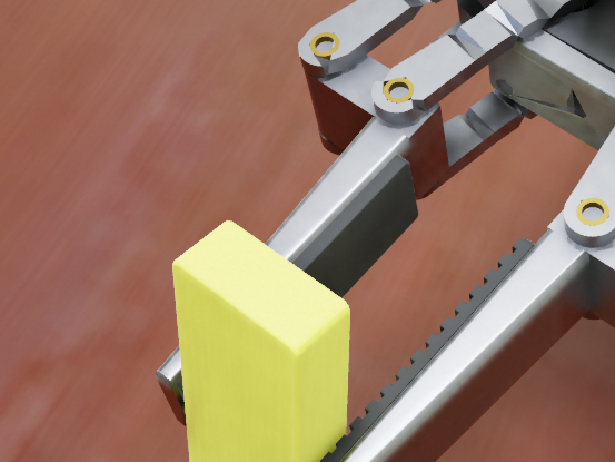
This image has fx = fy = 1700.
Operator: Let me know the depth of the long yellow block seen at [238, 320].
Robot: 27.4 centimetres
Operator: Which sits further from the lens, the spot at pixel [592, 272] or the spot at pixel [162, 227]?
Robot: the spot at pixel [162, 227]
Operator: Estimate the distance between the camera and the spot at pixel [72, 258].
Robot: 47.6 centimetres
Operator: What's the range from the camera to the spot at pixel [112, 429]?
Robot: 43.7 centimetres
Operator: Of the spot at pixel [10, 332] and the spot at pixel [480, 337], which has the smaller depth?
Robot: the spot at pixel [480, 337]
Operator: How much is the distance from the spot at pixel [112, 429] to the long yellow block seen at [238, 320]?
Robot: 17.1 centimetres
Operator: What depth would a depth sensor at the camera report for the spot at pixel [174, 58]?
Robot: 53.3 centimetres
Operator: Report the point-to-point distance between the spot at pixel [480, 337] and the spot at pixel [174, 58].
Robot: 25.1 centimetres
